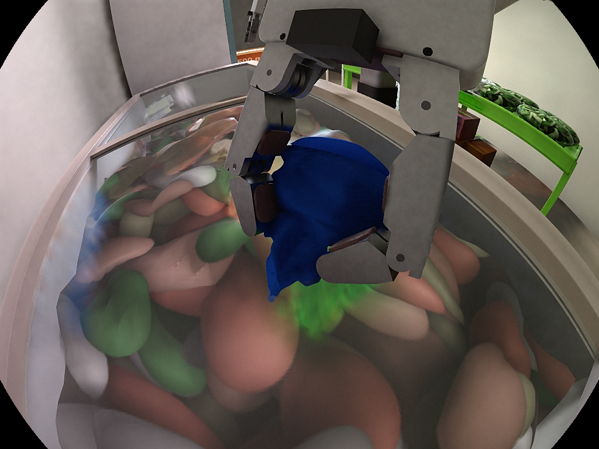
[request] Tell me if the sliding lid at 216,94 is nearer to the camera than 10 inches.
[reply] No.
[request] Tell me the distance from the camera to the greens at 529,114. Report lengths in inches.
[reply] 27.2
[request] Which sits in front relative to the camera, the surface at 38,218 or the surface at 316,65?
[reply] surface at 316,65
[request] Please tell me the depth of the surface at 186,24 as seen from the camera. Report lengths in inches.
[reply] 34.2
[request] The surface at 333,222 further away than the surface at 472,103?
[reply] No.
